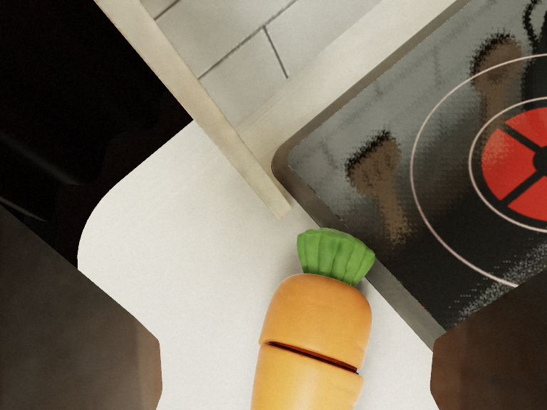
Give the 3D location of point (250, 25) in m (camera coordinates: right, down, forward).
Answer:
(-0.011, -0.084, 0.221)

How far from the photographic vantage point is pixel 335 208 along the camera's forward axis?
0.675ft

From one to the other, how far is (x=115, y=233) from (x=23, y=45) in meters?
0.810

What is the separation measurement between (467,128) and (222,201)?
0.117m

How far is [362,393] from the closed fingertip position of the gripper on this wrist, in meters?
0.090

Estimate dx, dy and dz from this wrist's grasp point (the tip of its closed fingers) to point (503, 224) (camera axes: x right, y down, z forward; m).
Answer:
(0.082, -0.025, 0.083)

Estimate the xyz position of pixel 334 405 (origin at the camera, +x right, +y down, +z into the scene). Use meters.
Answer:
(0.019, 0.062, 0.146)

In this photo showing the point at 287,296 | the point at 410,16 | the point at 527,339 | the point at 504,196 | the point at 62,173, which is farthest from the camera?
the point at 62,173

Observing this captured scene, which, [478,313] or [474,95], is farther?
[474,95]

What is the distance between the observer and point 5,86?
87.5 cm

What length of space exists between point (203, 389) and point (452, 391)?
13.3 cm

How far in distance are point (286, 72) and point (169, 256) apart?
11.4 cm

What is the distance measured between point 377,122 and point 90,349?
0.182 m

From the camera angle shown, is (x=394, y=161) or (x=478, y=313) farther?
(x=394, y=161)

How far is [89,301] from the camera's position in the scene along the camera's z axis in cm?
6.0

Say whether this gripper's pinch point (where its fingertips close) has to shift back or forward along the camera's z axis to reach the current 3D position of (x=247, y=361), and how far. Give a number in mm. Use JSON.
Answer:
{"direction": "forward", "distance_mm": 98}

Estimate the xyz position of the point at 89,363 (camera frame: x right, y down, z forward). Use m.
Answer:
(-0.024, 0.020, 0.060)

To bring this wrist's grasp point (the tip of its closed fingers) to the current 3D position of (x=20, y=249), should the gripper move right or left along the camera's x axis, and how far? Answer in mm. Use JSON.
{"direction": "left", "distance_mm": 29}

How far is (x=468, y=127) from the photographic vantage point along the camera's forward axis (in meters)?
0.201

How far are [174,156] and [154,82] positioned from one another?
3.009 ft

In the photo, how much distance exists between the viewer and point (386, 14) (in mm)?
251

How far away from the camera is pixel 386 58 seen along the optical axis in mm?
233

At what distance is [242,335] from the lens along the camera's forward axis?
0.651 feet

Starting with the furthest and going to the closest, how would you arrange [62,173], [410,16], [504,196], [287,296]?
1. [62,173]
2. [410,16]
3. [504,196]
4. [287,296]

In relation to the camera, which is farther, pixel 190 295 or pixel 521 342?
pixel 190 295

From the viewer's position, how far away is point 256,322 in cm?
19.9

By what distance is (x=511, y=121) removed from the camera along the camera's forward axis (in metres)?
0.195
